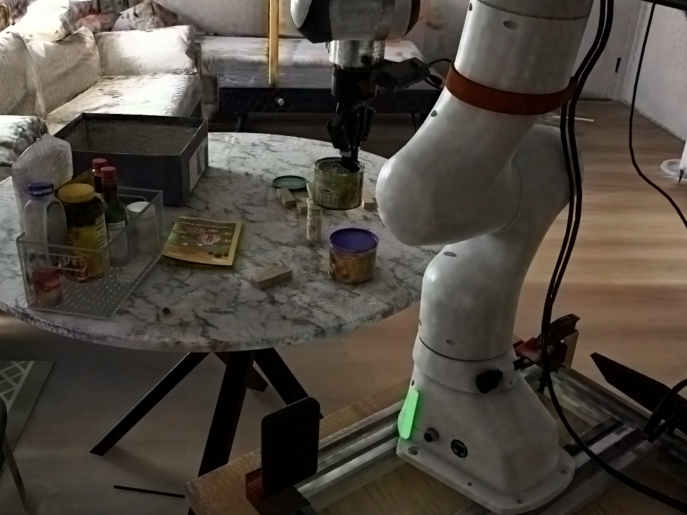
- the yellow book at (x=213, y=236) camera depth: 142 centimetres
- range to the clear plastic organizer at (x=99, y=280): 112 centimetres
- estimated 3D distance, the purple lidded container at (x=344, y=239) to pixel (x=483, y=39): 67 centimetres
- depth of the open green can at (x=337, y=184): 120 centimetres
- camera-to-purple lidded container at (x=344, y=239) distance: 131 centimetres
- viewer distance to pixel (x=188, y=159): 157 centimetres
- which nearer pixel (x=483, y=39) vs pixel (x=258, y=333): pixel (x=483, y=39)
